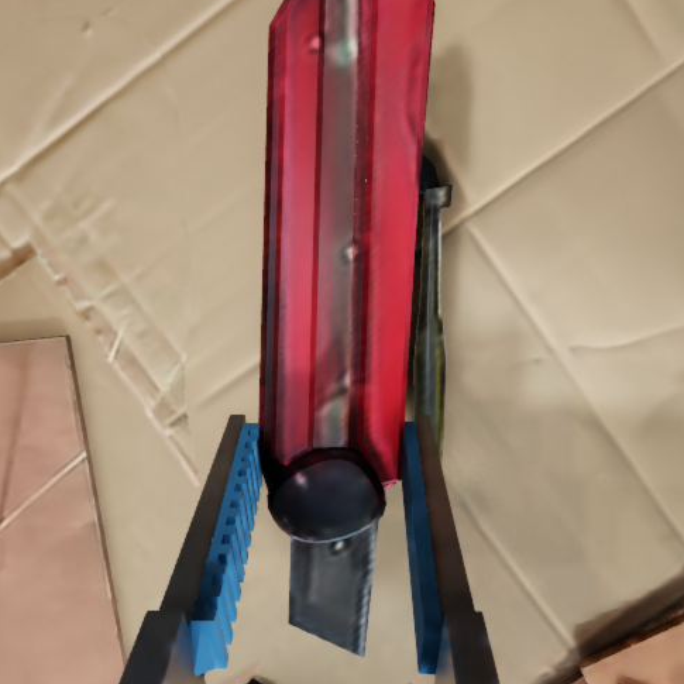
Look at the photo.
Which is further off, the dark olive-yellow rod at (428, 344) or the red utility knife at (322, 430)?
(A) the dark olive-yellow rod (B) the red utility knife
A
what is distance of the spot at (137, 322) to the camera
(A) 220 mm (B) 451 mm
A
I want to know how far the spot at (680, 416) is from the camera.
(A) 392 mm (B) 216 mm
B
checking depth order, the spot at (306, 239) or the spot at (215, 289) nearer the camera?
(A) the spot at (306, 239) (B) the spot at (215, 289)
A
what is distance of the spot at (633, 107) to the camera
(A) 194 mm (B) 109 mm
A
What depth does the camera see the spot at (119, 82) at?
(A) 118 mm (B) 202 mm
B
